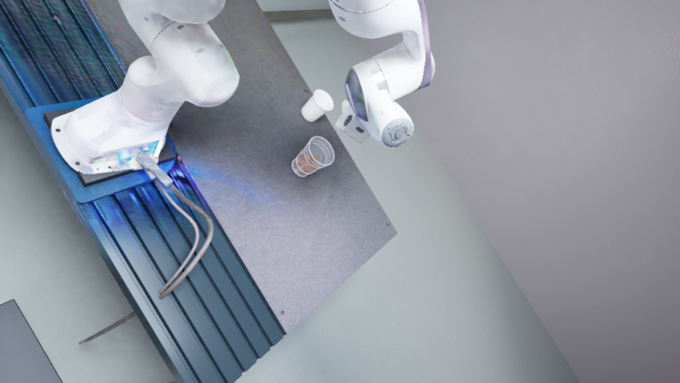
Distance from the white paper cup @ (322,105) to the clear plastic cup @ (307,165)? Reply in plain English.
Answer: Best guess: 307 mm.
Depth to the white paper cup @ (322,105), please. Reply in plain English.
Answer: 1337 mm, roughly.
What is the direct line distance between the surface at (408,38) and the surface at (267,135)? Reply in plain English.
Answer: Somewhere around 629 mm.
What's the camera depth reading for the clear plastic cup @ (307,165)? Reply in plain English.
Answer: Around 1133 mm.
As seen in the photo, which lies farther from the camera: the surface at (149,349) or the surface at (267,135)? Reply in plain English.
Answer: That's the surface at (149,349).
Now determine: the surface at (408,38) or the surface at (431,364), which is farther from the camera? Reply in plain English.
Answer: The surface at (431,364) is further.
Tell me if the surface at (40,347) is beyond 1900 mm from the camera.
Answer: No.
